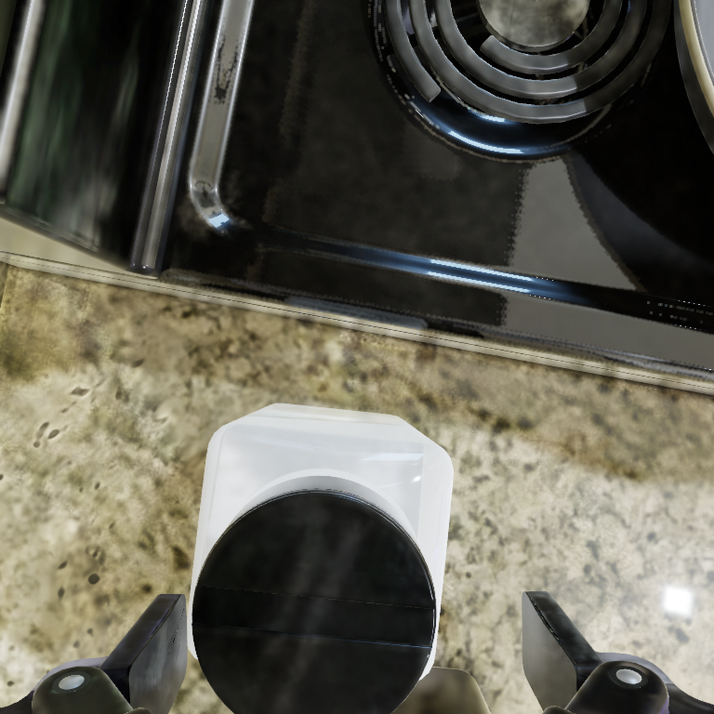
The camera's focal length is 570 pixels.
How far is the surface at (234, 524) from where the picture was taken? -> 126 mm
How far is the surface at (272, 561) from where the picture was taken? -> 126 mm
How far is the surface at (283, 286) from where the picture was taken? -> 239 mm
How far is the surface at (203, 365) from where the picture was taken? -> 295 mm
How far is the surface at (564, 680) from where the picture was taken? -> 115 mm
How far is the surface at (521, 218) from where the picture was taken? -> 251 mm
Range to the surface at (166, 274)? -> 239 mm
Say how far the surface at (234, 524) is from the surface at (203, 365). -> 180 mm
